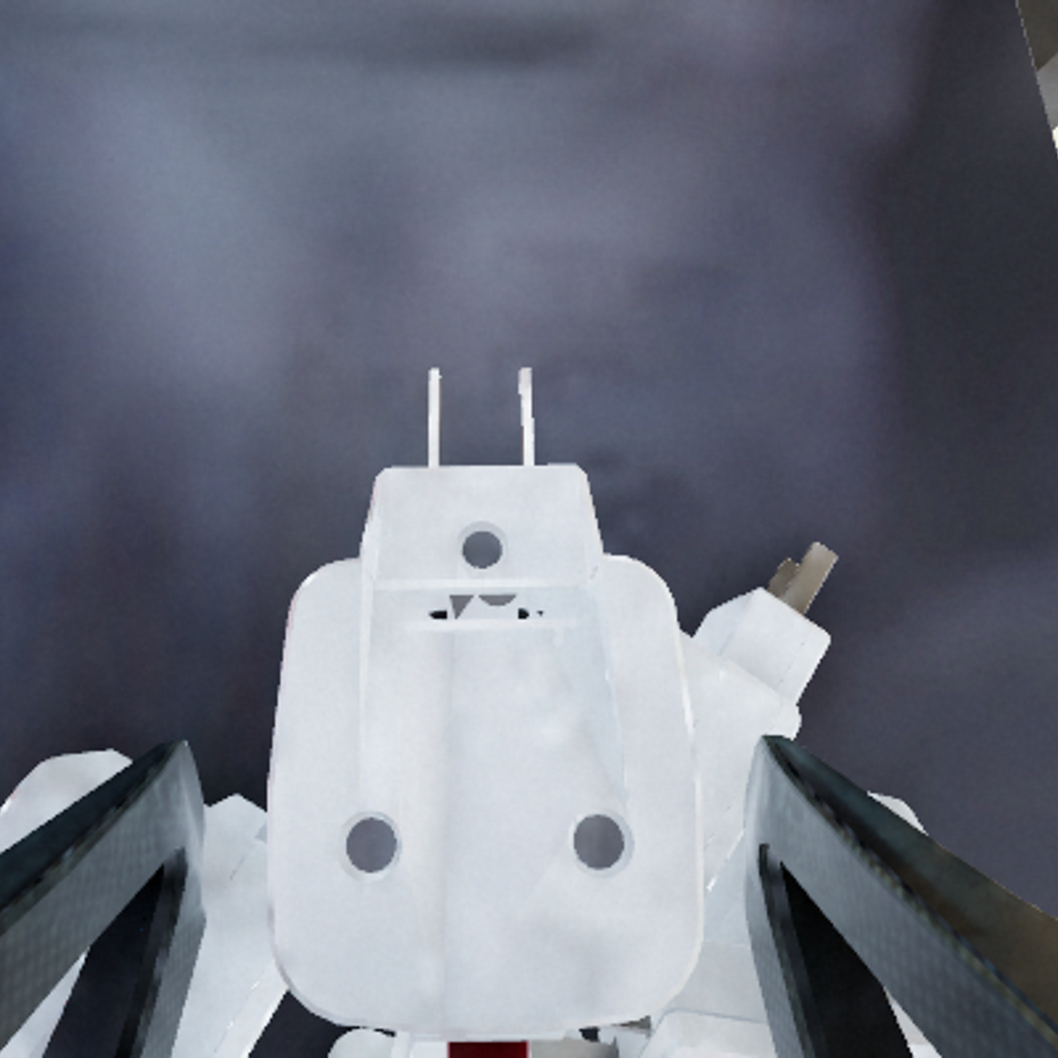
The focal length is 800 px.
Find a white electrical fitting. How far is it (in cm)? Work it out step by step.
Location: (538, 673)
Edges: (277, 712), (689, 712)
Size in the image = 689 - 277 = 412 px
True size ≈ 4.1 cm
Distance from the camera = focal length × true size / size in the image = 800 × 4.1 / 412 = 8.0 cm
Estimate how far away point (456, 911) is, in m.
0.075
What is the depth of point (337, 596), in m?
0.084
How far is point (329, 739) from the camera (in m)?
0.079
